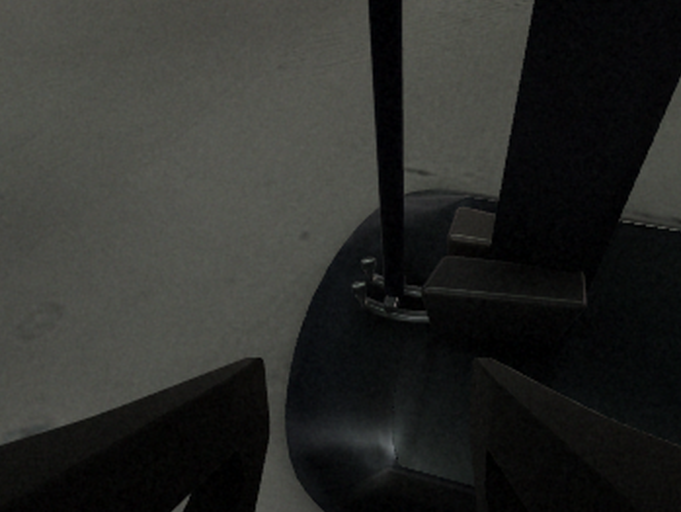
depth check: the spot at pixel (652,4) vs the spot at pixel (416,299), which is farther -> The spot at pixel (416,299)
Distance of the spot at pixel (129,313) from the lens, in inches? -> 10.2 in
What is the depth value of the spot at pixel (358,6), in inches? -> 17.3 in
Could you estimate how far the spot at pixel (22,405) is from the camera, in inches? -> 9.2 in
